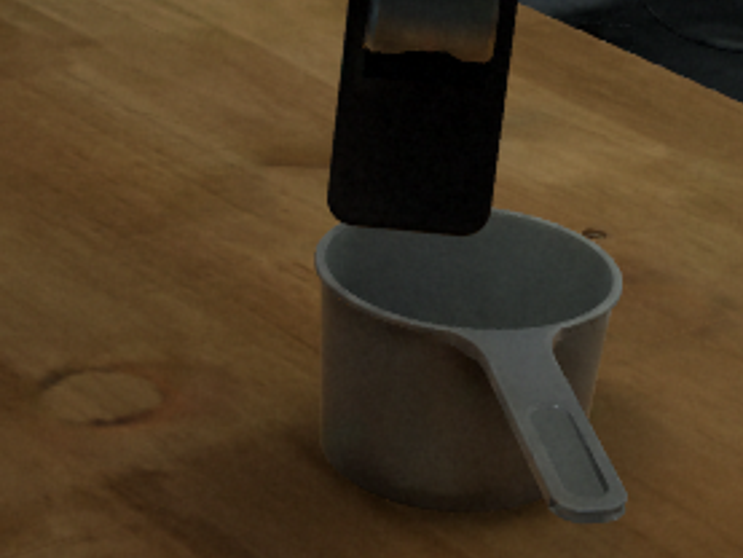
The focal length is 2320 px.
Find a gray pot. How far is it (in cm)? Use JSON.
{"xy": [508, 398], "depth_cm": 58.6}
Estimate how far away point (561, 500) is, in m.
0.55
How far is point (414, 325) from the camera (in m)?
0.61
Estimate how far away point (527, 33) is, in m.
1.03
